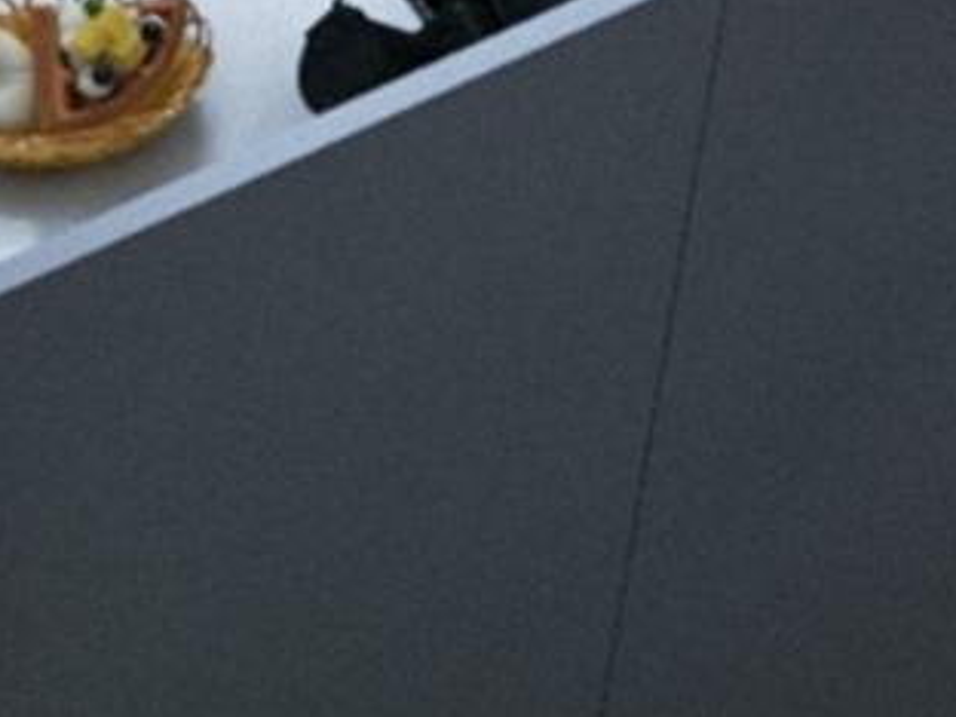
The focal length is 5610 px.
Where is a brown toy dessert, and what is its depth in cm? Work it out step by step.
Location: (105, 56)
Edges: (33, 68), (177, 55)
Size in pixels = √((177 - 33)² + (68 - 55)²) = 145 px
Actual size ≈ 8.2 cm
Depth = focal length · actual size / size in pixels = 5610 · 8.2 / 145 = 317.3 cm
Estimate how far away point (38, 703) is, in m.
2.562
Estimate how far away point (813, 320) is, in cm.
267.0
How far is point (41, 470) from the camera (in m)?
2.400
